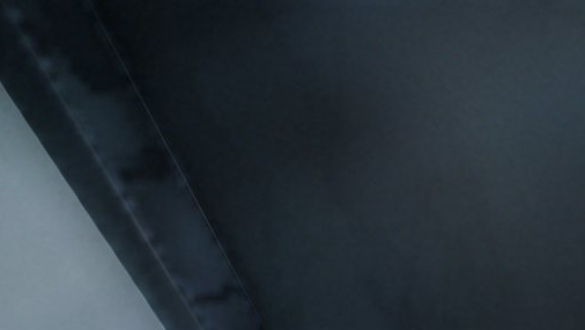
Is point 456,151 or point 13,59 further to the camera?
point 456,151

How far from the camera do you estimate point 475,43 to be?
150 millimetres

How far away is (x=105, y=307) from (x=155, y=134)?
0.069 meters

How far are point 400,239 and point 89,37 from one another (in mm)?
98

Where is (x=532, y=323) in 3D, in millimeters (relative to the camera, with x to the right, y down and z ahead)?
(77, 51, 204)

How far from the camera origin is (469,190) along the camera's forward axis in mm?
173

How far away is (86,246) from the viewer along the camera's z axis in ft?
0.591

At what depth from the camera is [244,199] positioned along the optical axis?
0.165 meters

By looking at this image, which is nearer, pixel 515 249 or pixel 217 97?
pixel 217 97

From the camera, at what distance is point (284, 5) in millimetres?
140

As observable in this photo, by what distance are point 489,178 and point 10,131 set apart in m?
0.124

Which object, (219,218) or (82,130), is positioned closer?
(82,130)

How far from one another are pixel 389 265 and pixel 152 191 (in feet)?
0.241

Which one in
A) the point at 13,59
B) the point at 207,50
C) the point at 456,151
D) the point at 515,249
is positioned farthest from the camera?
the point at 515,249

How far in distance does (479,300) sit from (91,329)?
119mm

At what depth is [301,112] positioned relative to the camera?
0.506ft

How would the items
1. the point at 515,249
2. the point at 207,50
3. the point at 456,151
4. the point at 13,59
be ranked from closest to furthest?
the point at 13,59
the point at 207,50
the point at 456,151
the point at 515,249

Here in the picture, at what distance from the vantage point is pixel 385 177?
16.7cm

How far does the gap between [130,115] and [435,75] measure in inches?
2.84

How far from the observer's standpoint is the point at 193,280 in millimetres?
161

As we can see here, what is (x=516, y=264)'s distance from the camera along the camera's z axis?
0.190 metres

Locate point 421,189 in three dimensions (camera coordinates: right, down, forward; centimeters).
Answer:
(3.4, 0.6, 17.1)

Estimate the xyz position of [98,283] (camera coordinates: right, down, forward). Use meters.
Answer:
(-0.057, 0.035, 0.188)
